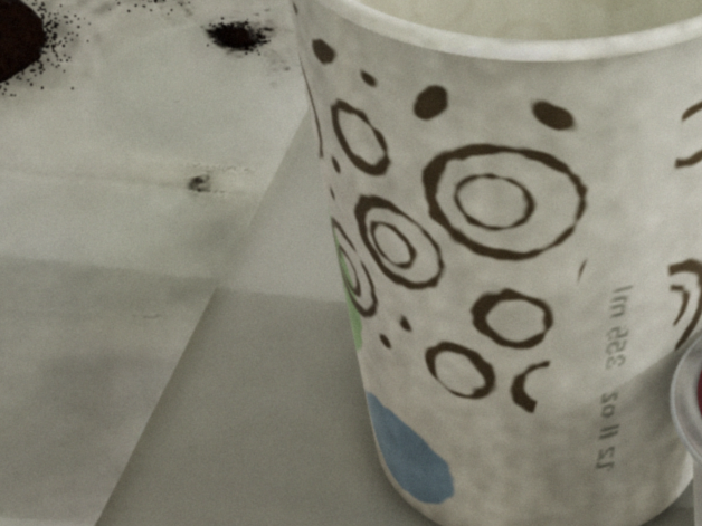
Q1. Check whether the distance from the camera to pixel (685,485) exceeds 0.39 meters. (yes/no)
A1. Yes.

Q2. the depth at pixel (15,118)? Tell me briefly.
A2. 0.58 meters or so.

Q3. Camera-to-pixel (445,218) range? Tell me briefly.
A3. Depth: 0.42 meters.

